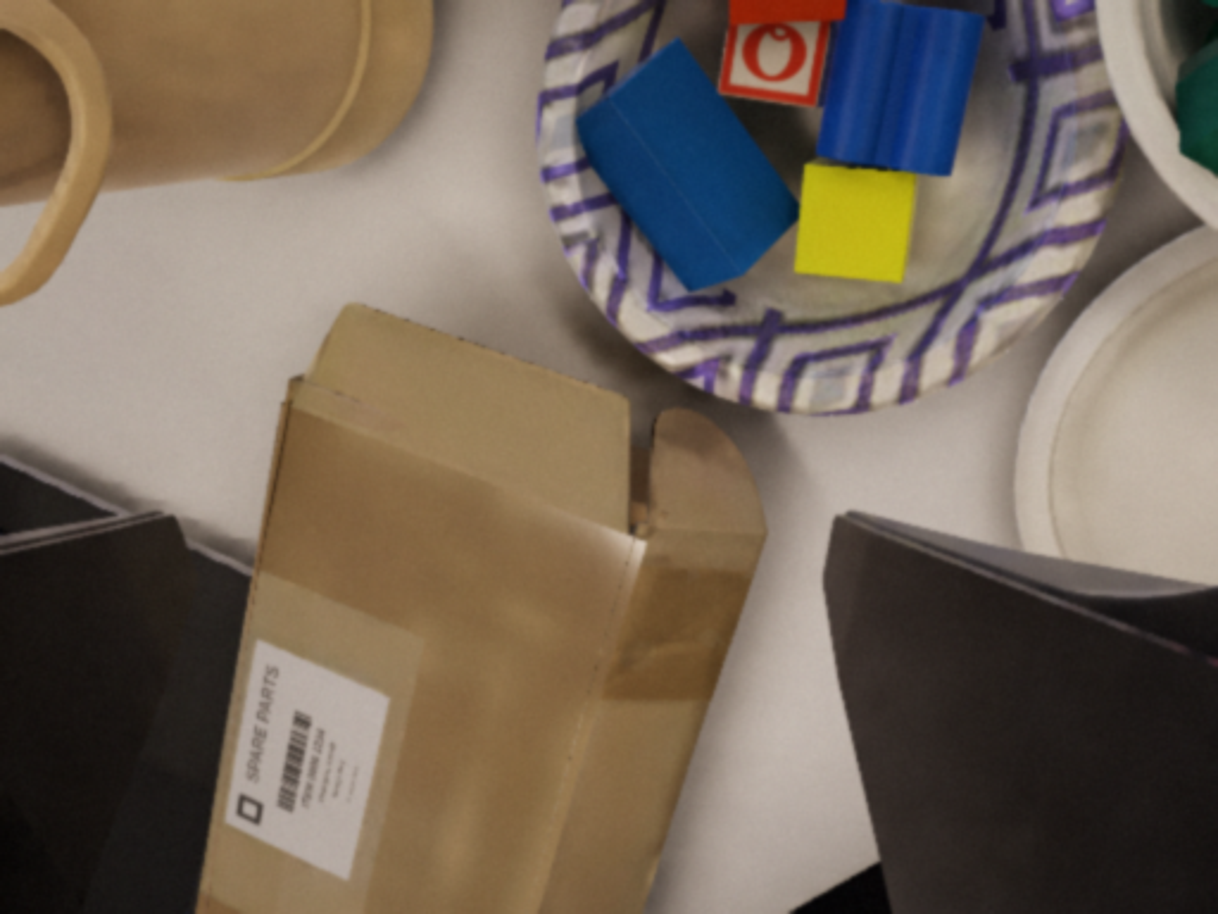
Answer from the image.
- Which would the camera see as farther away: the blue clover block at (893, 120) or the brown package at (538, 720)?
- the brown package
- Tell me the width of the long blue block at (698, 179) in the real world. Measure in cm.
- 4.0 cm
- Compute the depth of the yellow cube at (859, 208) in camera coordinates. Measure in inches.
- 12.8 in
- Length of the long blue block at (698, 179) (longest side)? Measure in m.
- 0.060 m
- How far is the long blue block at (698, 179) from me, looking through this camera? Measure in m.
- 0.325 m
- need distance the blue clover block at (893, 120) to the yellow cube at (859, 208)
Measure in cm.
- 2.4 cm
